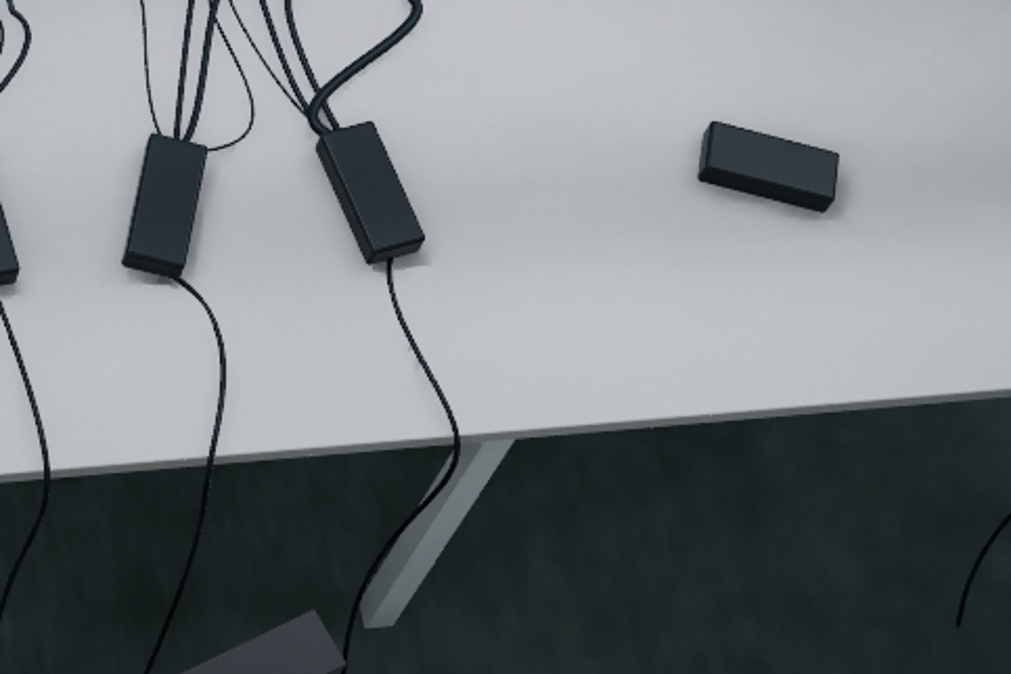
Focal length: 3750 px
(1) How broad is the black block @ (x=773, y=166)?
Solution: Approximately 0.07 m
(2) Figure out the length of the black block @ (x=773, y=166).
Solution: Approximately 0.16 m
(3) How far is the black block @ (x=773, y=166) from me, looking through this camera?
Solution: Approximately 4.38 m
